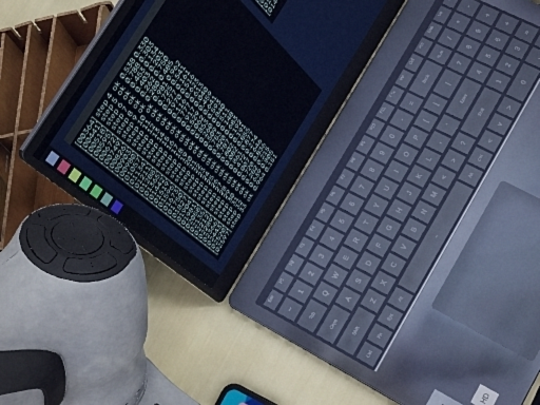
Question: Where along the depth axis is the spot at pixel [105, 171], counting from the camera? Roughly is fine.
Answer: roughly 77 centimetres

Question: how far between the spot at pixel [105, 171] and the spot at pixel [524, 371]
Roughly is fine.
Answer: roughly 36 centimetres

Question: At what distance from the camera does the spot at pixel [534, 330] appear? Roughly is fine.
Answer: roughly 83 centimetres

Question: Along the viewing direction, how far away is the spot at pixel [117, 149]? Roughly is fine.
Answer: roughly 77 centimetres

